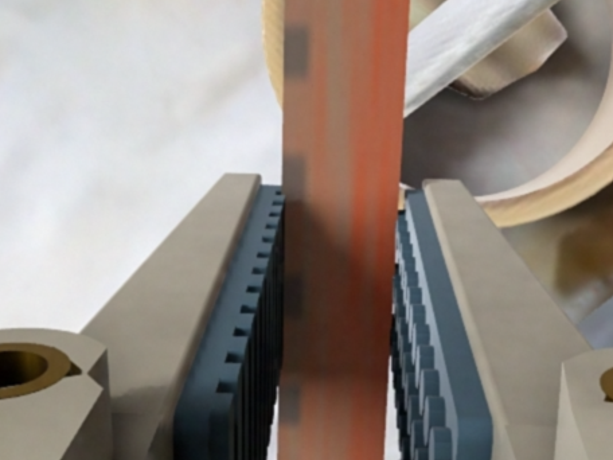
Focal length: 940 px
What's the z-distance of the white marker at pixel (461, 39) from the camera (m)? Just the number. 0.204
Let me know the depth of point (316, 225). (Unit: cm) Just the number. 10.0
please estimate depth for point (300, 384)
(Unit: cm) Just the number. 10.5
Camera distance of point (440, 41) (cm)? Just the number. 20.6
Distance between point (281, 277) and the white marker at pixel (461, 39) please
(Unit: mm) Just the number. 122
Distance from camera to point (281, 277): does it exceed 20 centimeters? No
